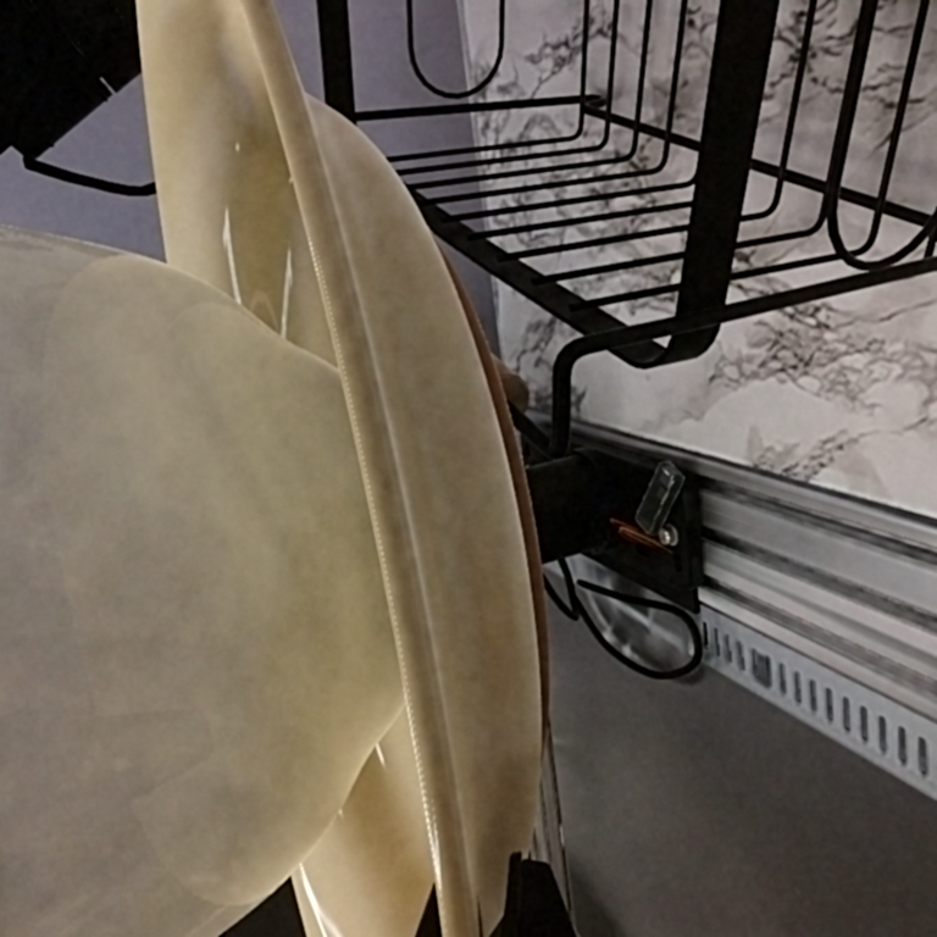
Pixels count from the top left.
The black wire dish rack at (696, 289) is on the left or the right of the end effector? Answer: right
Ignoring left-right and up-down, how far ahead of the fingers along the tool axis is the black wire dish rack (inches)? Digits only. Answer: 6.8
